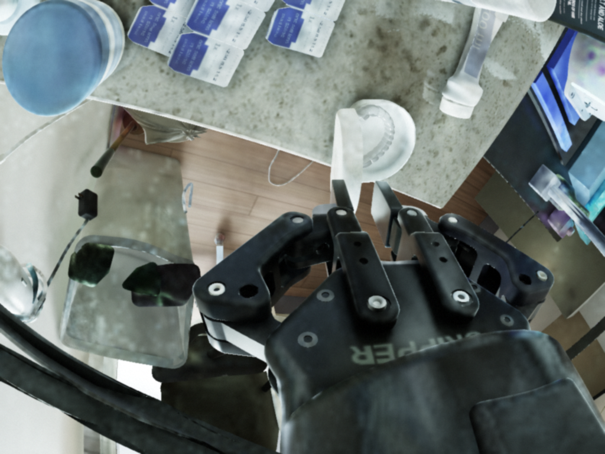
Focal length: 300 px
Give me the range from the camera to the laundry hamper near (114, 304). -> 815 mm.
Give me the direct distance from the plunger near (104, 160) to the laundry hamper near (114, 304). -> 476 mm.
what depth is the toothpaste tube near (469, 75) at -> 210 mm.
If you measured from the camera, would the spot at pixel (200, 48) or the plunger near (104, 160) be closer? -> The spot at pixel (200, 48).
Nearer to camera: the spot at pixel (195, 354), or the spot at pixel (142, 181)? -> The spot at pixel (142, 181).
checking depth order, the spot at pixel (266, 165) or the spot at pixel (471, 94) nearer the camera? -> The spot at pixel (471, 94).
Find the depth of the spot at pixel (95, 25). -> 100 mm.
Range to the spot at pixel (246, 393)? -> 1359 mm.
